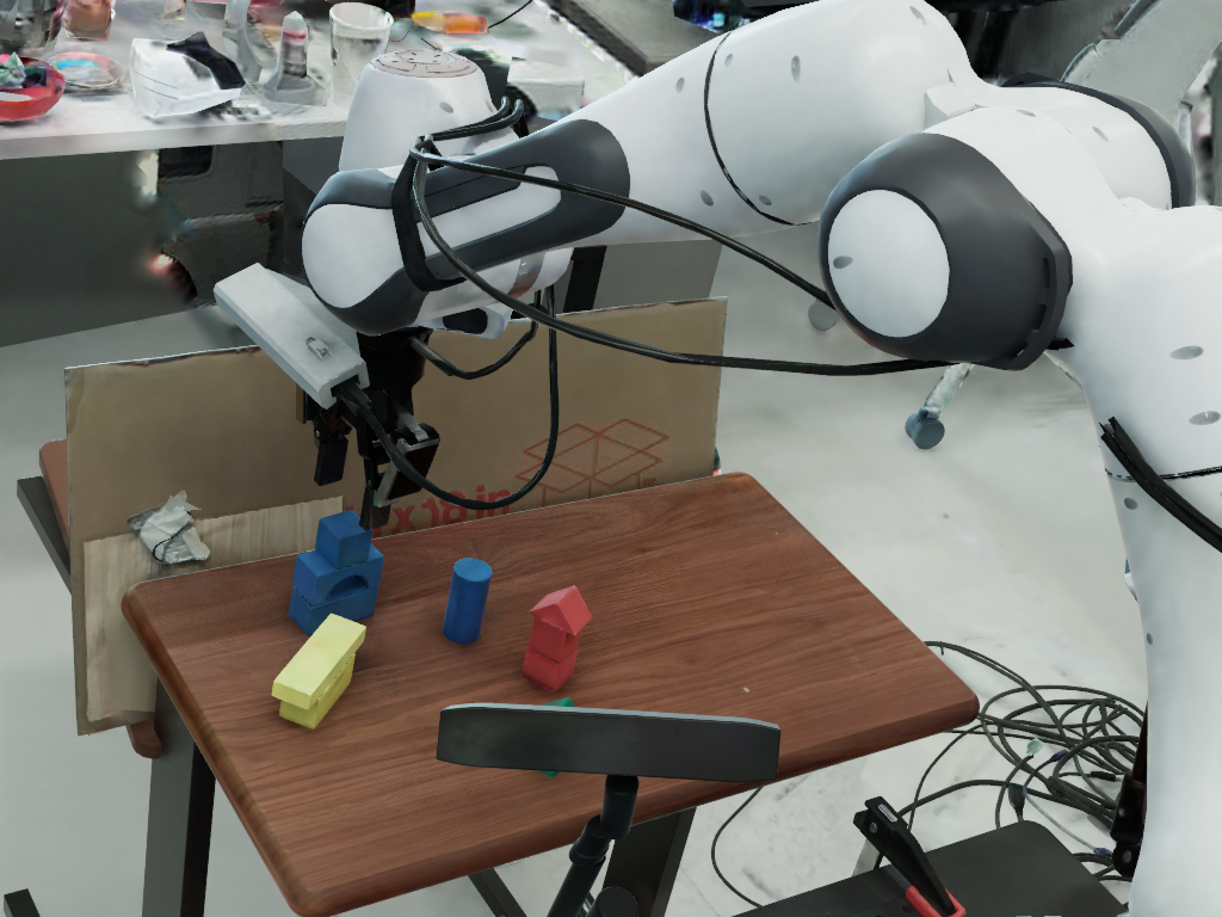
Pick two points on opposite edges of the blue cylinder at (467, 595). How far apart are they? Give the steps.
Actual span ≈ 6.7 cm
Endpoints: (458, 643), (475, 559)
Apparent span = √((475 - 458)² + (643 - 559)²) = 86 px
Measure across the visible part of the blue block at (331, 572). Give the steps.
Actual span ≈ 7.2 cm
Endpoints: (292, 585), (384, 556)
Apparent span = √((384 - 292)² + (585 - 556)²) = 96 px
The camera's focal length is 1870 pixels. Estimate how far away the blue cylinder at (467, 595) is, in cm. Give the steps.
Depth = focal length · actual span / apparent span = 1870 · 6.7 / 86 = 145.7 cm
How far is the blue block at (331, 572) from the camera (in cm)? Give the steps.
Depth = focal length · actual span / apparent span = 1870 · 7.2 / 96 = 140.2 cm
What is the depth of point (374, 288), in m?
1.095
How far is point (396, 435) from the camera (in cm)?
129.5
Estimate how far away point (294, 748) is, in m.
1.307
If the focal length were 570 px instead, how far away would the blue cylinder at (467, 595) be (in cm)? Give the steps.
Depth = focal length · actual span / apparent span = 570 · 6.7 / 86 = 44.4 cm
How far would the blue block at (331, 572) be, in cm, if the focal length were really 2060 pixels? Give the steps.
Depth = focal length · actual span / apparent span = 2060 · 7.2 / 96 = 154.5 cm
